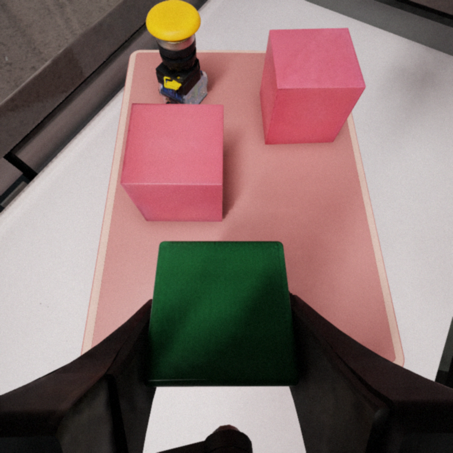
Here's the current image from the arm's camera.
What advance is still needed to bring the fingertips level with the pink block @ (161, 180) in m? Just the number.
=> 0.055
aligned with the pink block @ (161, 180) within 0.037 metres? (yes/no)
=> No.
